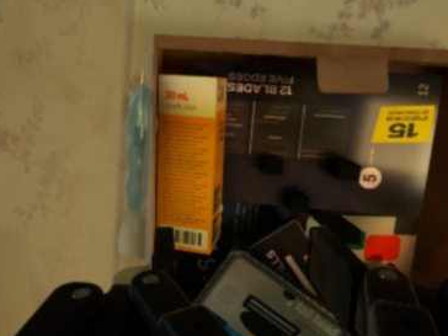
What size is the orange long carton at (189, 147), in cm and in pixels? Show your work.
Physical span ≈ 13.2 cm
Edge pixels: (185, 250), (193, 76)
Span in the image = sqrt((193 - 185)^2 + (250 - 76)^2) = 174 px
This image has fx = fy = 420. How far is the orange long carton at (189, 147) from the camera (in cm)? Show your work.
Depth = focal length * physical span / span in the image = 420 * 13.2 / 174 = 31.9 cm
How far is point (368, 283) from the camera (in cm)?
11.6
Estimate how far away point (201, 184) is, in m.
0.307
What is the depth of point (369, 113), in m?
0.334
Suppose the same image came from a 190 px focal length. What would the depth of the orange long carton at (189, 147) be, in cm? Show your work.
Depth = focal length * physical span / span in the image = 190 * 13.2 / 174 = 14.4 cm
